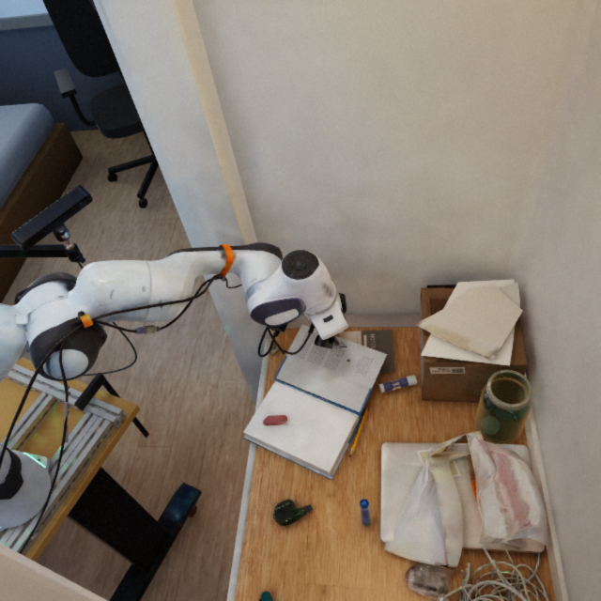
(1) How much depth separates the tangled white cables seen at <507, 585> from the surface at <188, 505>?
Options: 253 centimeters | 87 centimeters | 148 centimeters
Solution: 87 centimeters
(2) Please report the distance between the lens and the surface at <534, 167>.
Options: 204 centimeters | 107 centimeters
Solution: 107 centimeters
(3) How far back from the lens is the white bag seen at <497, 467>?
Options: 111 centimeters | 218 centimeters
Solution: 111 centimeters
(4) Is the surface at <387, 361> or the green glass jar seen at <491, 423> the nearer one?
Options: the green glass jar seen at <491, 423> | the surface at <387, 361>
Solution: the green glass jar seen at <491, 423>
(5) Camera-wise, the surface at <63, 493> or the surface at <557, 371>, which is closer?
Options: the surface at <63, 493> | the surface at <557, 371>
Solution: the surface at <557, 371>
(6) what is distance of the paper seen at <477, 312> to the camera
Options: 62 centimeters | 121 centimeters | 32 centimeters
Solution: 121 centimeters
(7) Tell me which of the open book seen at <327, 372> and the surface at <597, 332> sits nearer to the lens.
Options: the open book seen at <327, 372> | the surface at <597, 332>
Solution: the surface at <597, 332>
